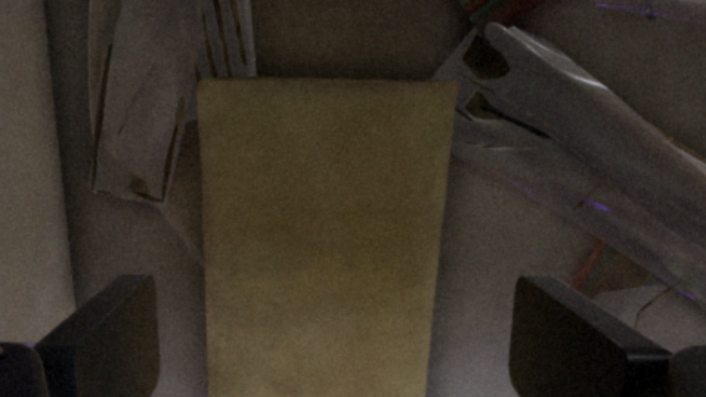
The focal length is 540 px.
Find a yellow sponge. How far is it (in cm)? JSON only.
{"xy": [330, 287], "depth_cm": 16.0}
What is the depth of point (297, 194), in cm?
15.1
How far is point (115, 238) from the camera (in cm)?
17.8
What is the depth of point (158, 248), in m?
0.180
